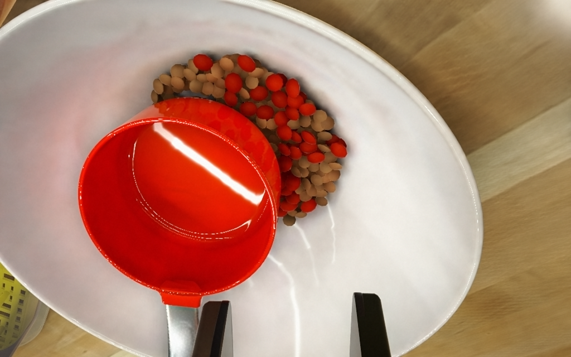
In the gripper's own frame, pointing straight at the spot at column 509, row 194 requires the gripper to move down.
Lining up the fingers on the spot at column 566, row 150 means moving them 11.5cm to the right and 0.3cm up.
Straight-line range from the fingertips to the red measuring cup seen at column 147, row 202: 12.1cm.
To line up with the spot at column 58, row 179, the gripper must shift left.
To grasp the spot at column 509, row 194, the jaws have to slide right.
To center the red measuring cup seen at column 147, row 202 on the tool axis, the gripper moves 6.0cm to the left and 2.1cm down.
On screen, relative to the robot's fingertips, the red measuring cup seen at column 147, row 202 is higher.
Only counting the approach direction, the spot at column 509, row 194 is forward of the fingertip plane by 11.4cm.
